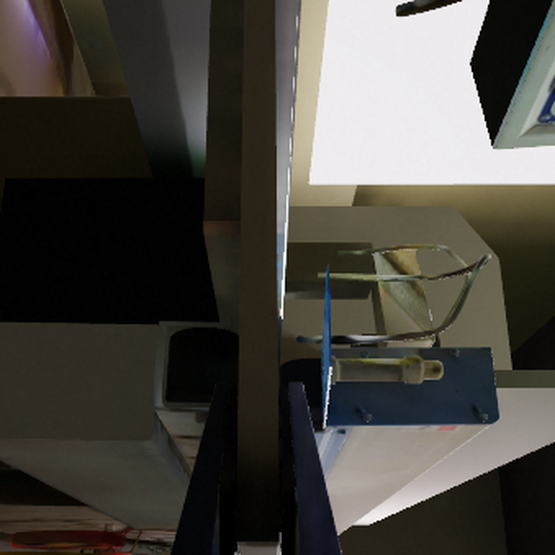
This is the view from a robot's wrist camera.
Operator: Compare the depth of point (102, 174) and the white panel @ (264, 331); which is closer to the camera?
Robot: The white panel @ (264, 331).
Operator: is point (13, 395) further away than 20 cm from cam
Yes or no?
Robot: Yes.
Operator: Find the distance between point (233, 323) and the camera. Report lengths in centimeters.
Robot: About 38.5 cm.
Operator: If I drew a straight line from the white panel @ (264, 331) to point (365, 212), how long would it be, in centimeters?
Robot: About 180.7 cm.
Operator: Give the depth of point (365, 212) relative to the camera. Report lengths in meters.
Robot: About 1.971 m.
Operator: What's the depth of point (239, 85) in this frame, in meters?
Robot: About 0.303 m.
